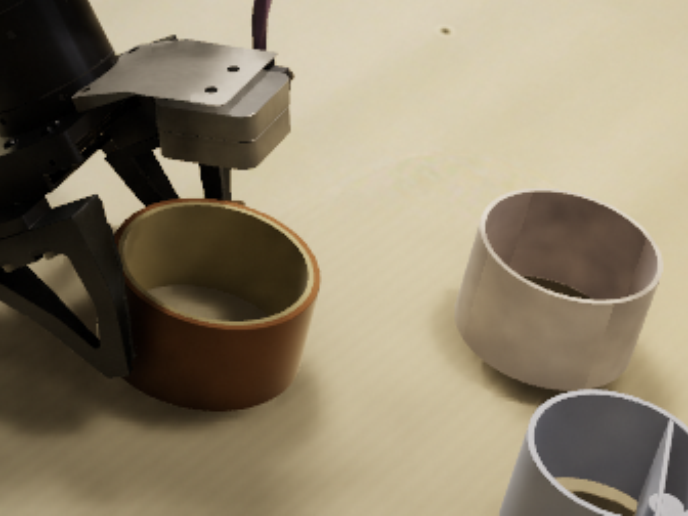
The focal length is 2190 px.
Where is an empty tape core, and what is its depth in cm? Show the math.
Position in the image: (525, 240)
Edge pixels: (469, 260), (644, 319)
Span in the image = sqrt((644 - 469)^2 + (319 - 260)^2) = 185 px
True span ≈ 7.8 cm
Distance = focal length * true span / span in the image = 2190 * 7.8 / 185 = 92.3 cm
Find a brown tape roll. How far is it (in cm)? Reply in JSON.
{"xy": [222, 373], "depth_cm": 86.6}
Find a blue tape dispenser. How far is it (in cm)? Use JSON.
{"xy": [619, 445], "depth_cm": 86.6}
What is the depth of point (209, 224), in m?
0.922
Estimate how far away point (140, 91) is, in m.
0.827
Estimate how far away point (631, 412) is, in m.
0.856
